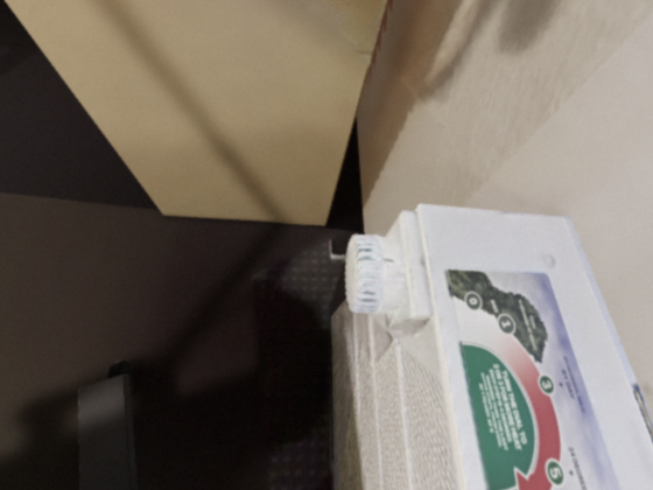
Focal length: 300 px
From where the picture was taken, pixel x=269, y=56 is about 42 centimeters away.
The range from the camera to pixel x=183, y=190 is 72 centimeters.
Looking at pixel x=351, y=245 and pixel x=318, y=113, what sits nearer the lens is pixel x=351, y=245.
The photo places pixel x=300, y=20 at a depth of 38 centimeters.
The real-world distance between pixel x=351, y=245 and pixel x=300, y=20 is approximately 32 centimeters.
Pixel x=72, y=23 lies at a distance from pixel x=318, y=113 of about 34 centimeters.
